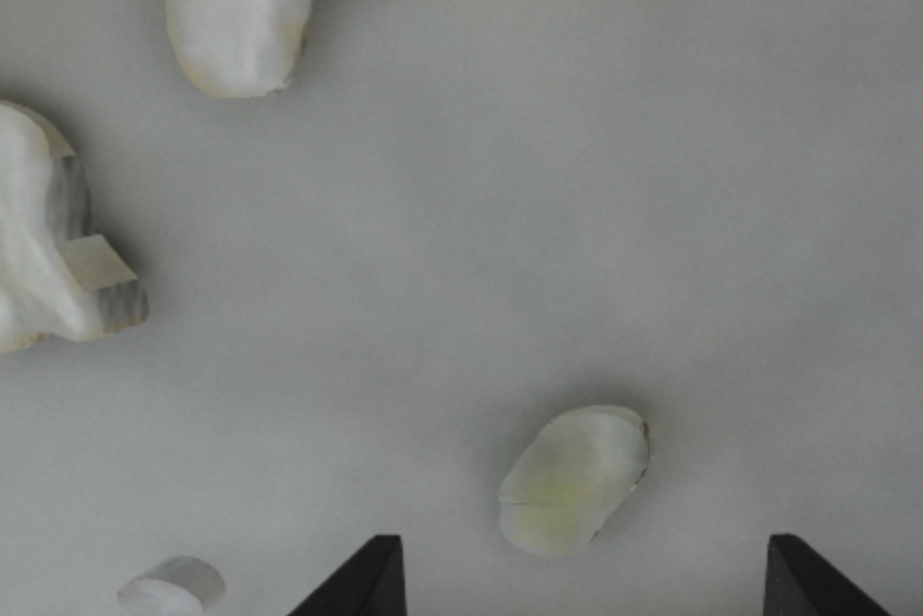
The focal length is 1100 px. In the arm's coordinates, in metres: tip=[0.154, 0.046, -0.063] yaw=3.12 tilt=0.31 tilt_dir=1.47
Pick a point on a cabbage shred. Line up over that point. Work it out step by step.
Cabbage shred: at (580, 482)
Going straight down, the gripper lands at: (586, 464)
Gap right in the picture ≈ -0.001 m
Gap up in the picture ≈ -0.003 m
Picture right, in the arm's axes = (cos(yaw), sin(yaw)) = (cos(3.12), sin(3.12)) = (-1.000, 0.022)
Picture up, in the arm's axes = (-sin(yaw), cos(yaw)) = (-0.022, -1.000)
Move = gap right × picture right + gap up × picture up = -0.001 × (-1.000, 0.022) + (-0.003) × (-0.022, -1.000) = (0.001, 0.003) m
Target = tip + move = (0.154, 0.046) + (0.001, 0.003) = (0.155, 0.049) m
Length of the move = √(0.001² + 0.003²) = 0.003 m
Lined up before moving (within 0.02 m)? 0.003 < 0.02, so yes
